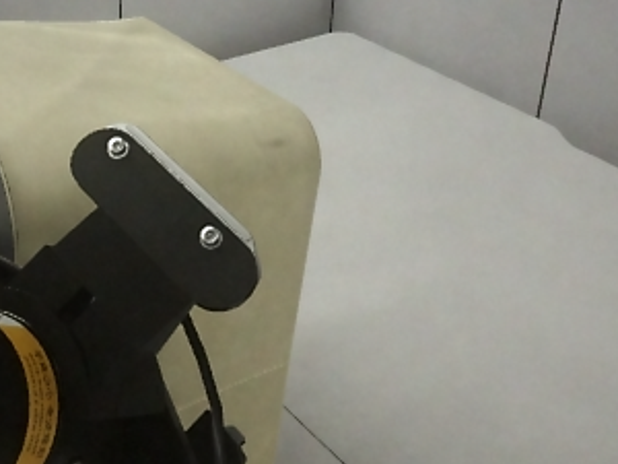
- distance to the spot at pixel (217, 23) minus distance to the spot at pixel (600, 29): 0.188 m
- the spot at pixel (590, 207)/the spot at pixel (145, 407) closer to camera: the spot at pixel (145, 407)
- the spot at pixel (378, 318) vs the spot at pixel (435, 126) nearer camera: the spot at pixel (378, 318)
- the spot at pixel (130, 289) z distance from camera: 0.294 m
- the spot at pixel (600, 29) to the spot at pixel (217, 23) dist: 0.519 m
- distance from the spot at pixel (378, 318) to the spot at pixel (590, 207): 0.328 m
